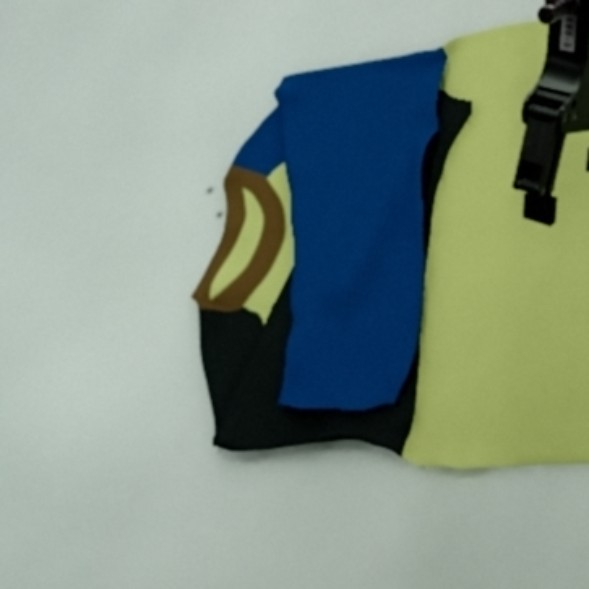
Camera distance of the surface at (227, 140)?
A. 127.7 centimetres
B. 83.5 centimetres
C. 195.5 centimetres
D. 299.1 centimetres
B. 83.5 centimetres
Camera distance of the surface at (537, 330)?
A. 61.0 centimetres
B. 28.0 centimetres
A. 61.0 centimetres
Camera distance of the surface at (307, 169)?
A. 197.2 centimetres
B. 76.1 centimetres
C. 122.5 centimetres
B. 76.1 centimetres
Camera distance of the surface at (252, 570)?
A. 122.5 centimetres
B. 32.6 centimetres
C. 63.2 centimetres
C. 63.2 centimetres
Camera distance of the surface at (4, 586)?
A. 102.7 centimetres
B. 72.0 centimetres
B. 72.0 centimetres
